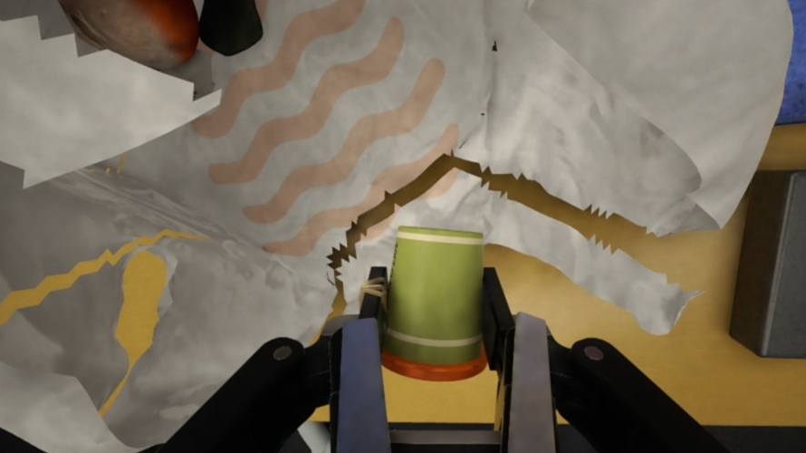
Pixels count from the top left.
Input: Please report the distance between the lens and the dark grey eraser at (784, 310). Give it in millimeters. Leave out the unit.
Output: 209
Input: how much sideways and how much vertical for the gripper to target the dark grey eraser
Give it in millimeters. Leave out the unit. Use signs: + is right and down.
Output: 230, 52
